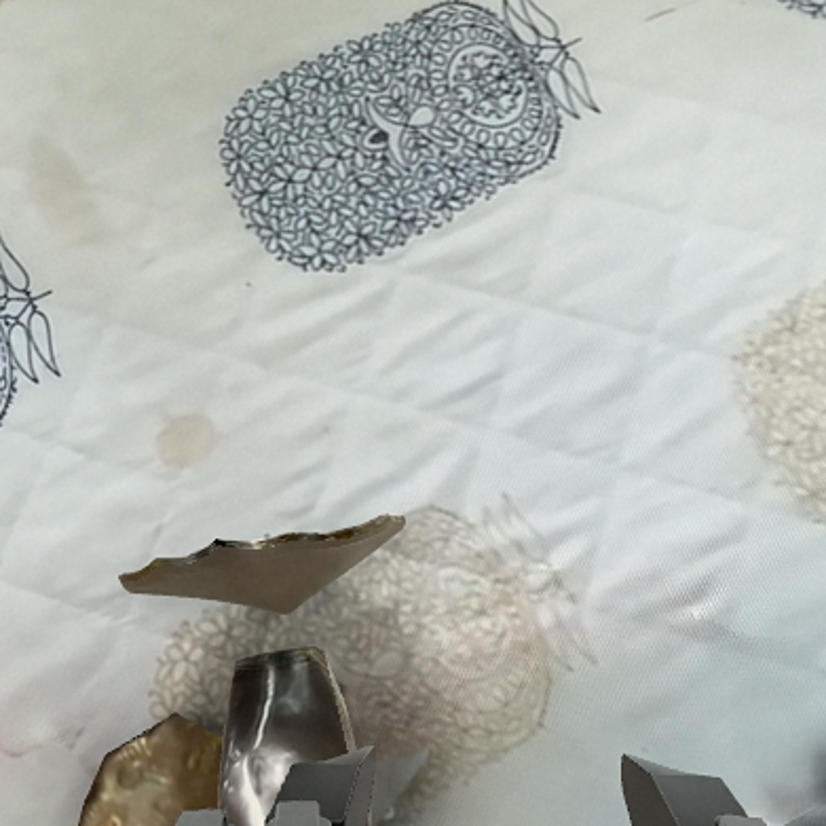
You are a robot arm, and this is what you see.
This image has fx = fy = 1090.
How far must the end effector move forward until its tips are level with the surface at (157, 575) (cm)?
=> about 5.7 centimeters
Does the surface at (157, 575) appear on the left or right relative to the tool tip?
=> left
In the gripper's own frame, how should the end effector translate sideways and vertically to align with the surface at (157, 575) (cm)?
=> 8.7 centimeters left and 3.0 centimeters up
